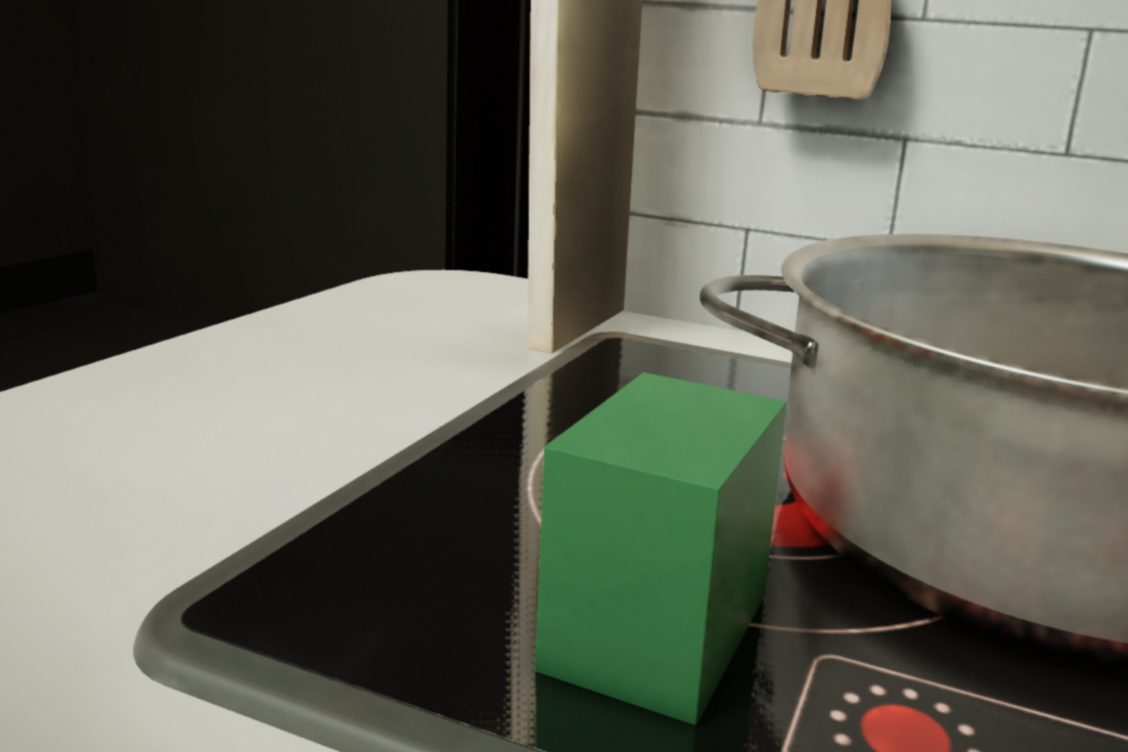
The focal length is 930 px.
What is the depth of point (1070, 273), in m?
0.24
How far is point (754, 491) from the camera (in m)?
0.14
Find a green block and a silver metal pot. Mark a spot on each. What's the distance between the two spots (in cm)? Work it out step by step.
Green block: at (680, 602), depth ≈ 13.0 cm
Silver metal pot: at (1021, 370), depth ≈ 13.6 cm
Difference across the image ≈ 6.0 cm
Depth difference = 13.6 - 13.0 = 0.6 cm
Straight-line distance = sqrt(difference across the image^2 + depth difference^2) = sqrt(6.0^2 + 0.6^2) = 6.0 cm
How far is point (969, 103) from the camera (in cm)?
29.6
